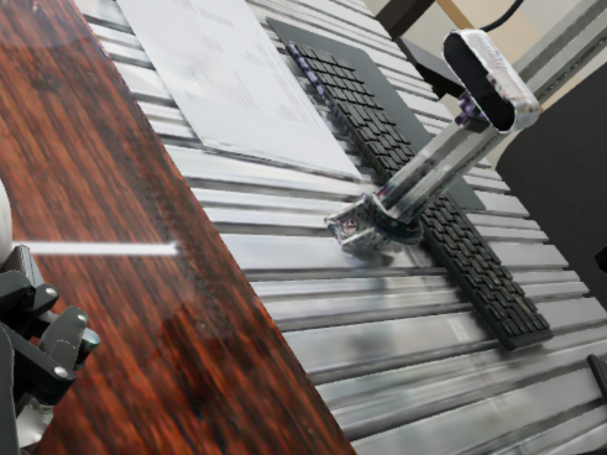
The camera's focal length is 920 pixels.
How distant is the black keyboard at (521, 318) from pixel (80, 256)? [inches] A rough figure will do. Answer: 18
Please compute the straight-line distance between pixel (335, 71) and pixel (493, 16). [inches] A rough figure will do. Answer: 53
How far is pixel (125, 142) located from pixel (550, 350)? [inches] A rough figure will do. Answer: 19
Could you work out the distance between pixel (106, 213) and pixel (309, 192)? [inches] A rough figure will do. Answer: 10
What's the z-distance of the black keyboard at (521, 318) from the camera? [inches] A rough figure will do. Answer: 33
How far off is pixel (309, 192) from whoever took this picture? [inches] A rough figure will do. Answer: 30
